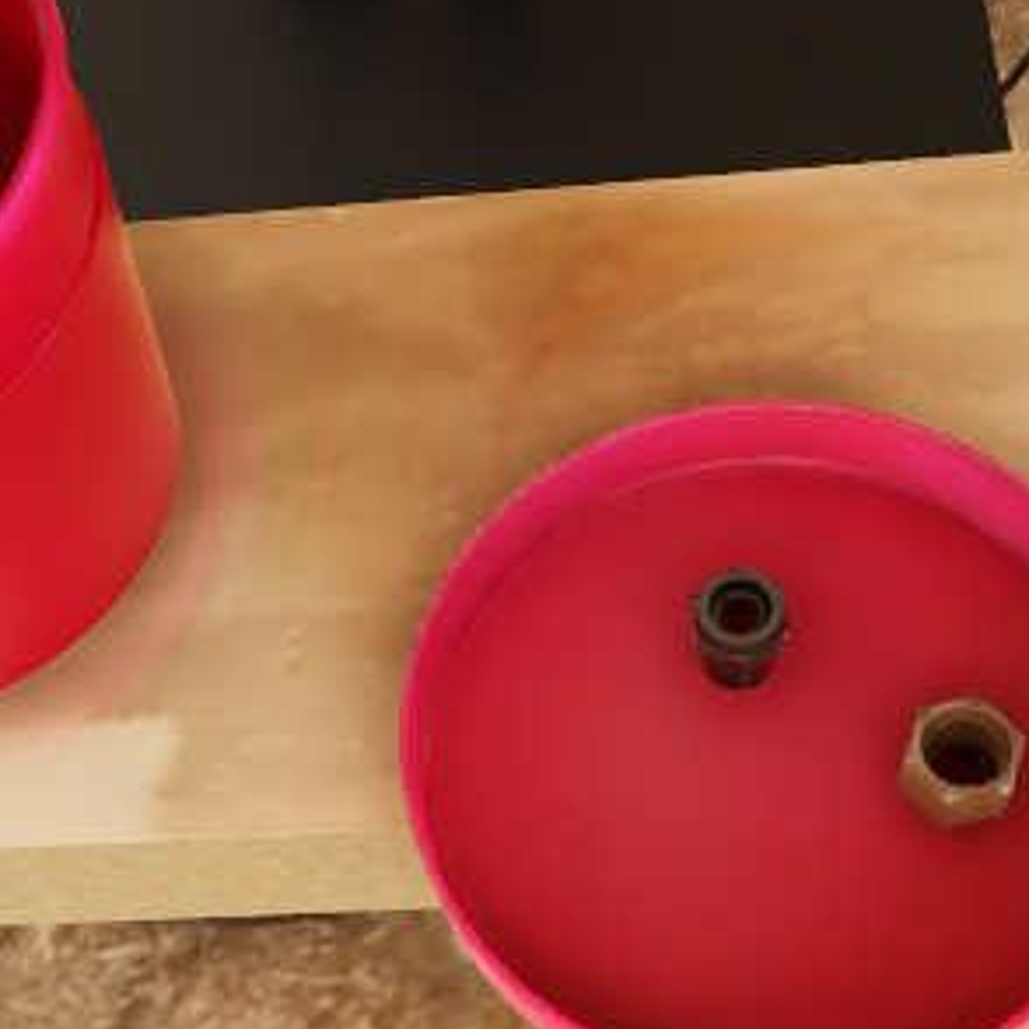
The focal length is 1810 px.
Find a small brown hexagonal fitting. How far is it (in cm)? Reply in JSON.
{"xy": [978, 729], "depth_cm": 28.9}
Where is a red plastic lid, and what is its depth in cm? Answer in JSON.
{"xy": [680, 901], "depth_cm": 28.9}
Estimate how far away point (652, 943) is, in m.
0.29
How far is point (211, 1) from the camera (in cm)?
101.3
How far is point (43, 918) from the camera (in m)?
0.35
